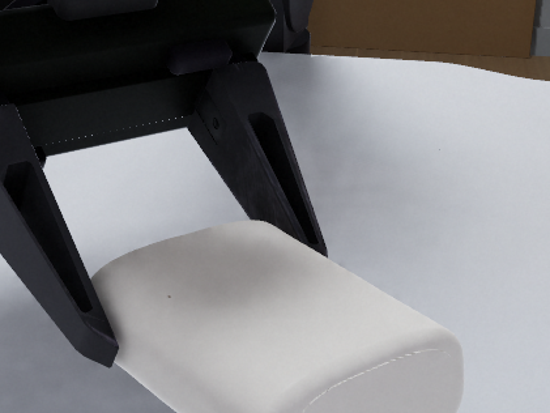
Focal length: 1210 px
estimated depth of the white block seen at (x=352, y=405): 10.2 in
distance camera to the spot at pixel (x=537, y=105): 25.0 in
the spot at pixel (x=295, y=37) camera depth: 29.3 in
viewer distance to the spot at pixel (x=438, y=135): 23.2 in
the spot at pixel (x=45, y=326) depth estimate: 16.0 in
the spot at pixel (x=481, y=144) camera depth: 22.8 in
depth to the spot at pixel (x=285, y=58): 27.6 in
